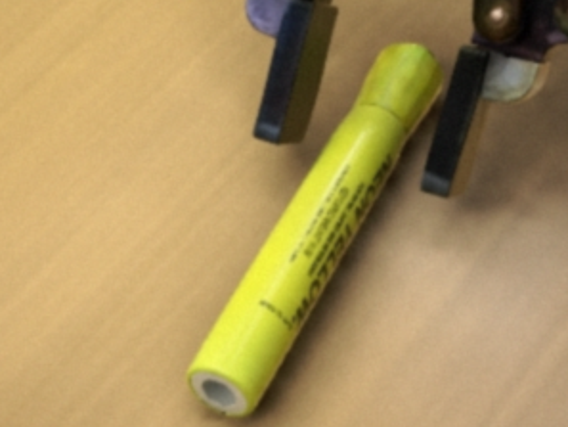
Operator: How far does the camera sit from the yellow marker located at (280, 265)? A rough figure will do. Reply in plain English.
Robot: Roughly 15 in from the viewpoint.
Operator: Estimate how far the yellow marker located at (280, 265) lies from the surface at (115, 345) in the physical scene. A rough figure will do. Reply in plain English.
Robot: Straight line: 2 in.
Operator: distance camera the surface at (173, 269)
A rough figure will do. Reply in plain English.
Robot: The camera is 16 in from the surface at (173, 269).
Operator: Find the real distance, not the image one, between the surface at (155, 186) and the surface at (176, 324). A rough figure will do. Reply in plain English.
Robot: roughly 2 in
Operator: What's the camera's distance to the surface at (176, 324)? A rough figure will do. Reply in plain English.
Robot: It's about 16 in away.
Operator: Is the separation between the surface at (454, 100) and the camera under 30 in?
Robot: yes
